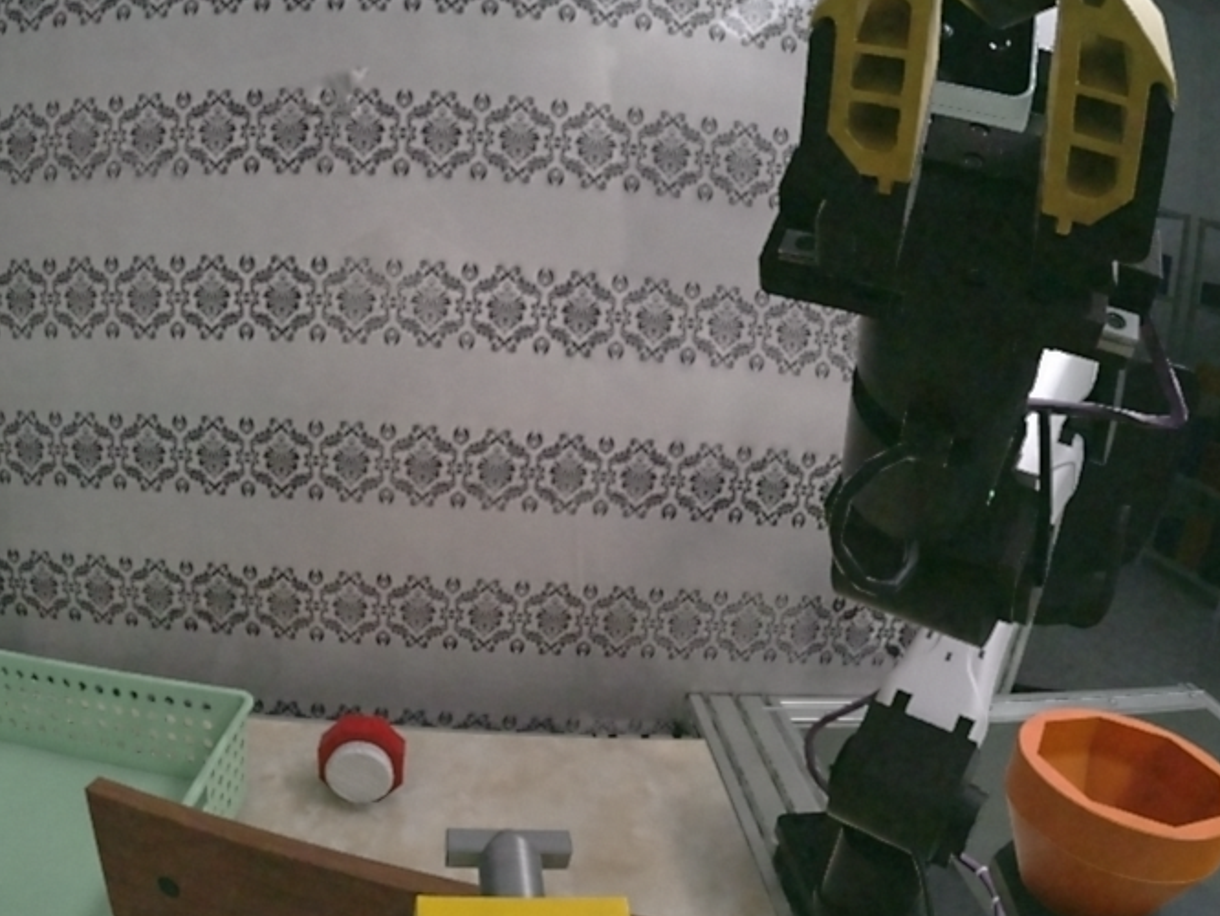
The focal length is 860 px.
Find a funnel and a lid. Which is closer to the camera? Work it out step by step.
Funnel: at (1138, 830), depth ~ 11.6 cm
Lid: at (370, 761), depth ~ 57.4 cm
Depths: 11.6 < 57.4
Answer: funnel
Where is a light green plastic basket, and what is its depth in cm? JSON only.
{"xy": [15, 889], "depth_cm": 45.7}
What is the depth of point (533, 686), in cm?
77.8
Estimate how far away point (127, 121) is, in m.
0.602
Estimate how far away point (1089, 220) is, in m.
0.142
